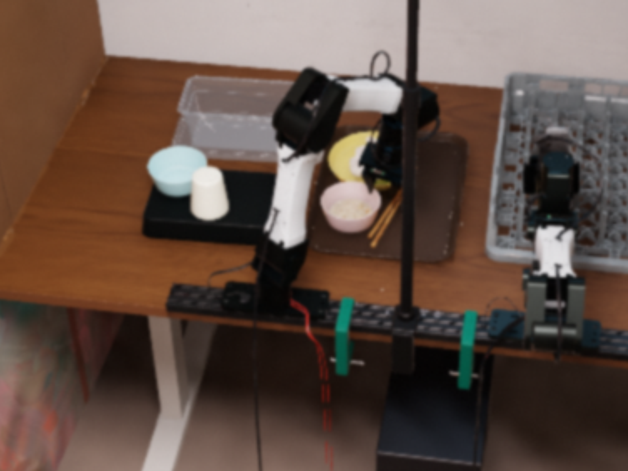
The pale pink bowl located at (339,189) — depth? Report lengths in meters.
Answer: Close to 2.97 meters.
The spot at pixel (585,361) — depth? Report lengths in meters.
Answer: Close to 2.69 meters.
The blue bowl located at (162,169) — depth? Report lengths in meters.
Answer: Close to 3.01 meters.
The spot at pixel (22,84) — depth? Report lengths in meters.
Answer: Close to 2.94 meters.
The spot at pixel (518,219) — depth? Report lengths in meters.
Answer: Close to 2.86 meters.
The spot at pixel (131,426) — depth? Report lengths in meters.
Answer: Close to 3.56 meters.
Which of the spot at pixel (152,266) and the spot at pixel (263,460) is the camera farther from?
Answer: I think the spot at pixel (263,460).
